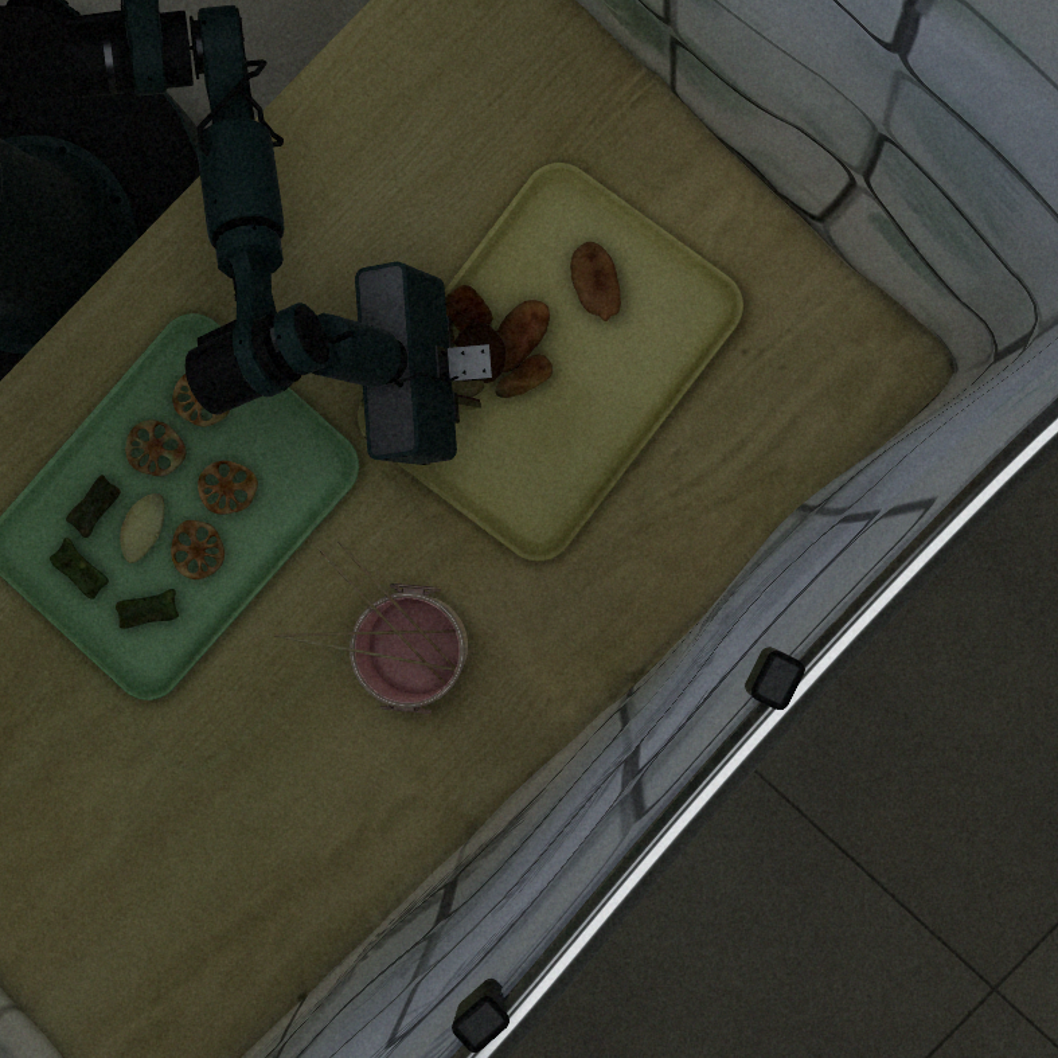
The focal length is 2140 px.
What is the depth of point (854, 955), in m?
2.56
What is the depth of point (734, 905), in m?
2.58
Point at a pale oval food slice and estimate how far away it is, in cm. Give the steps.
Location: (149, 527)
Edge pixels: (125, 559), (158, 493)
Apparent span = √((158 - 125)² + (559 - 493)²) = 74 px
True span ≈ 6.6 cm
Distance from the camera = focal length · true span / apparent span = 2140 · 6.6 / 74 = 190.9 cm
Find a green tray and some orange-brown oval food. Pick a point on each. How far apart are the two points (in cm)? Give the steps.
Green tray: pixel (293, 498), depth ≈ 192.1 cm
Orange-brown oval food: pixel (584, 268), depth ≈ 186.5 cm
Difference across the image ≈ 32.2 cm
Depth difference = 192.1 - 186.5 = 5.6 cm
Straight-line distance = √(difference across the image² + depth difference²) = √(32.2² + 5.6²) = 32.7 cm
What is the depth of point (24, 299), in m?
2.30
